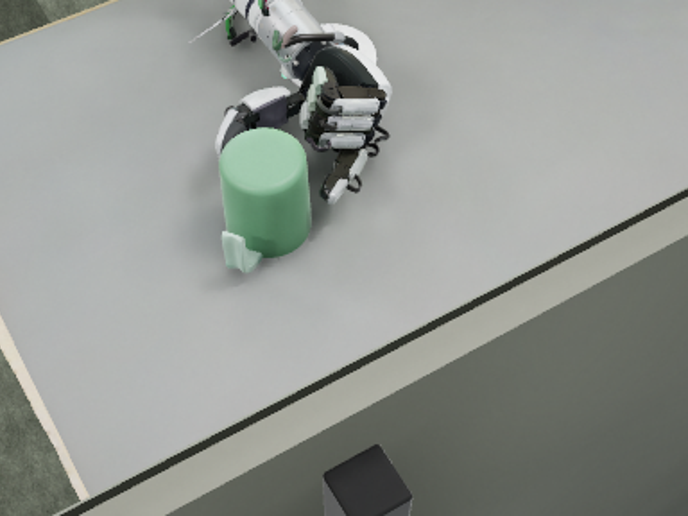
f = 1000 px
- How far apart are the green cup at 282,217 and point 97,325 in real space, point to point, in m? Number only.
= 0.201
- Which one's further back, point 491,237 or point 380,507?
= point 491,237
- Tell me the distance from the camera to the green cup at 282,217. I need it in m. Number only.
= 0.931
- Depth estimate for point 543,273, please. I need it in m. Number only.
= 0.377
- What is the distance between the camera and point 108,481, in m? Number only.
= 0.849
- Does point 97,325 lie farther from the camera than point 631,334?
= yes
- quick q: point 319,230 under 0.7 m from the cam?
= no
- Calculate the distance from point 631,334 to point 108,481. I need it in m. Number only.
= 0.544
